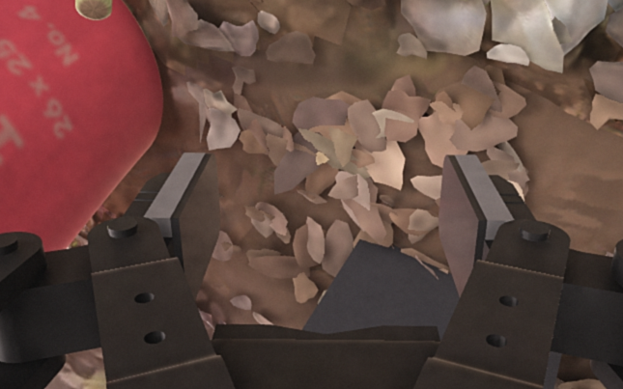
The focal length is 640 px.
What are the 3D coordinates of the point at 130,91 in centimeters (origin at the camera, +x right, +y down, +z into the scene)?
(-11.1, -6.3, 39.9)

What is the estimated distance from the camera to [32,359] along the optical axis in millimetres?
110

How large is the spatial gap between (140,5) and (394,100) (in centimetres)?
17.1

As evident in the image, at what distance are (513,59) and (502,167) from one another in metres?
0.08

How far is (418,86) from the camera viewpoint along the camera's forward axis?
1.141ft

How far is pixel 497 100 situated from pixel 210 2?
6.56 inches

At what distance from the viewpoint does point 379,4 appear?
0.33 metres

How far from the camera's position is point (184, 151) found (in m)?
0.46

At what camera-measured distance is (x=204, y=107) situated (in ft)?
1.39

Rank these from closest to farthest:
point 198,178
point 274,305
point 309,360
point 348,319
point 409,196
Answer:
point 309,360
point 198,178
point 348,319
point 409,196
point 274,305

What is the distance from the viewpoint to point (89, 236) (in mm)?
111

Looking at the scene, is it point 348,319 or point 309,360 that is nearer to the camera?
point 309,360

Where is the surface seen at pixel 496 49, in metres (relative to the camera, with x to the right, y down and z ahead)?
(0.080, -0.063, 0.278)

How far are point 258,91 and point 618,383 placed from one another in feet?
1.05

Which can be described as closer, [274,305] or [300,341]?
[300,341]

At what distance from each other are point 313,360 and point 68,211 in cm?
31.6

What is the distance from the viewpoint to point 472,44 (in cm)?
30.1

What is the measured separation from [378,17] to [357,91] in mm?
46

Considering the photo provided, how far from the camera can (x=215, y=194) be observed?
0.505 feet

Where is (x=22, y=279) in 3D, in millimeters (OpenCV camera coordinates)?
(-46, 13, 103)

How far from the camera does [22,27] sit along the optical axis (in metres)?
0.34

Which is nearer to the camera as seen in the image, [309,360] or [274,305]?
[309,360]

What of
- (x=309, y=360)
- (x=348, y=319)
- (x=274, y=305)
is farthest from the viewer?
(x=274, y=305)
